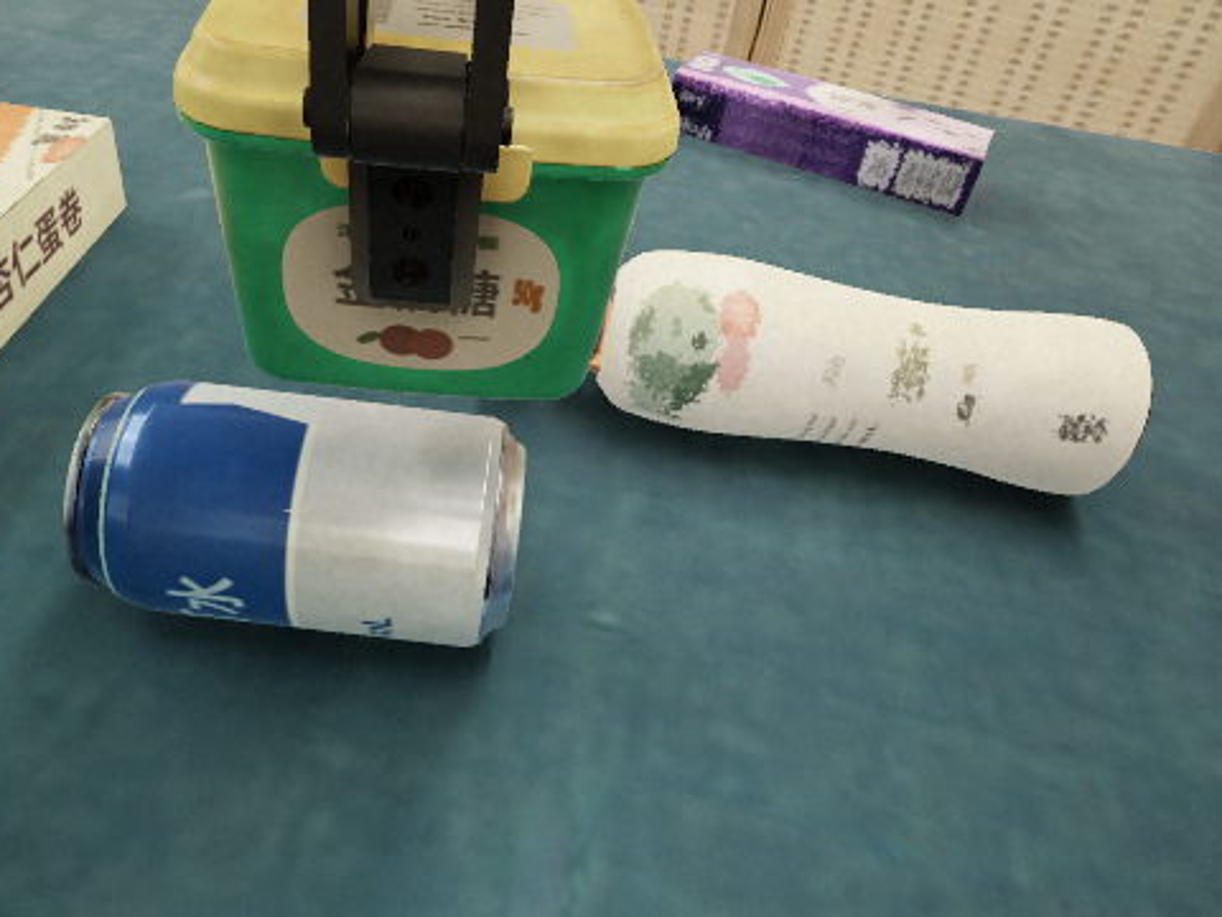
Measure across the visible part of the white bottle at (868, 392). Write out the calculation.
True size ≈ 5.3 cm
Endpoints: (859, 445), (885, 296)
Size in pixels = √((885 - 859)² + (445 - 296)²) = 151 px
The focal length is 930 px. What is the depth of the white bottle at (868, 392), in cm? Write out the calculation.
Distance = focal length · true size / size in pixels = 930 · 5.3 / 151 = 32.6 cm
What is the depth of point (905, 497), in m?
0.34
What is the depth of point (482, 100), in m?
0.12
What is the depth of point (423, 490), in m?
0.23
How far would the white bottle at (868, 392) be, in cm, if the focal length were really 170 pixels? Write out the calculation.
Distance = focal length · true size / size in pixels = 170 · 5.3 / 151 = 6.0 cm
